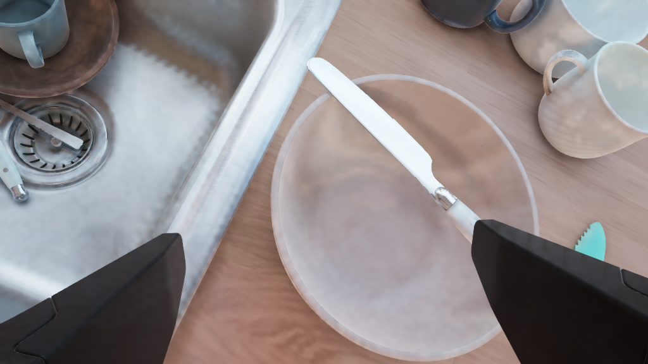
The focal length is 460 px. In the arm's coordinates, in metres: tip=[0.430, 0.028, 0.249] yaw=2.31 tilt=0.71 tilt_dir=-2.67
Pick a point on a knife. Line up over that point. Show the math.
Knife: at (348, 93)
Where the gripper would land: (235, 301)
Offset right in the image ≈ 0.068 m
Offset up in the image ≈ 0.131 m
Image right, in the arm's axes = (cos(yaw), sin(yaw)) = (cos(2.31), sin(2.31)) = (-0.674, 0.739)
Image up, in the arm's axes = (-sin(yaw), cos(yaw)) = (-0.739, -0.674)
Move = offset right × image right + offset up × image up = 0.068 × (-0.674, 0.739) + 0.131 × (-0.739, -0.674) = (-0.143, -0.038) m
New position = tip + move = (0.430, 0.028) + (-0.143, -0.038) = (0.287, -0.010) m
Length of the move = √((-0.143)² + (-0.038)²) = 0.148 m
Already lined up (within 0.02 m)? 0.148 ≥ 0.02, so no
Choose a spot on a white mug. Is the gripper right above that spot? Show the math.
White mug: at (606, 108)
Where the gripper would land: (235, 301)
Offset right in the image ≈ 0.298 m
Offset up in the image ≈ 0.141 m
Image right, in the arm's axes = (cos(yaw), sin(yaw)) = (cos(2.31), sin(2.31)) = (-0.674, 0.739)
Image up, in the arm's axes = (-sin(yaw), cos(yaw)) = (-0.739, -0.674)
Move = offset right × image right + offset up × image up = 0.298 × (-0.674, 0.739) + 0.141 × (-0.739, -0.674) = (-0.305, 0.125) m
New position = tip + move = (0.430, 0.028) + (-0.305, 0.125) = (0.125, 0.153) m
Length of the move = √((-0.305)² + 0.125²) = 0.330 m
Lined up (within 0.02 m)? 0.330 ≥ 0.02, so no
